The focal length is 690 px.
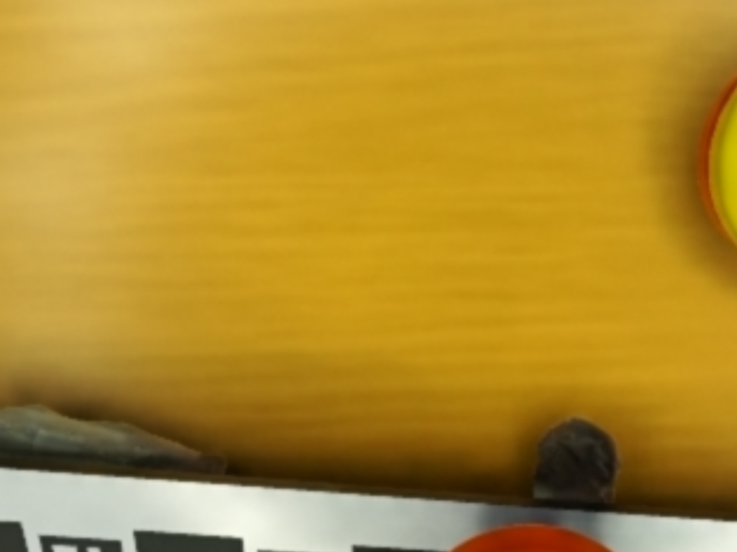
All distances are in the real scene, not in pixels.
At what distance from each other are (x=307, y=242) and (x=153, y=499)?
0.180ft

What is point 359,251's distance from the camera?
0.460ft

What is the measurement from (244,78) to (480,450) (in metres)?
0.08

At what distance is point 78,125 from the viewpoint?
149 millimetres

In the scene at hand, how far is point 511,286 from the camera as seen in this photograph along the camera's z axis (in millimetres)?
134

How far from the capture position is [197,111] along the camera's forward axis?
0.14 m

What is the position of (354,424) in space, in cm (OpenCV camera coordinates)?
(-0.2, 3.2, 14.6)

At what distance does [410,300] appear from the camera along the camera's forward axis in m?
0.14

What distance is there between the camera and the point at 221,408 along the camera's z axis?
0.15 m

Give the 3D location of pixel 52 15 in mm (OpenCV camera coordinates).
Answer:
(-50, -42, 147)

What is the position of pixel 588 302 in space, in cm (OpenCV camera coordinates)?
(4.3, 0.5, 13.1)

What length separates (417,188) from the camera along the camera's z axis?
13.6 cm

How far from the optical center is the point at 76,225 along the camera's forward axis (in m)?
0.15

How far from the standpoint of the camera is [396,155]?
0.14 metres
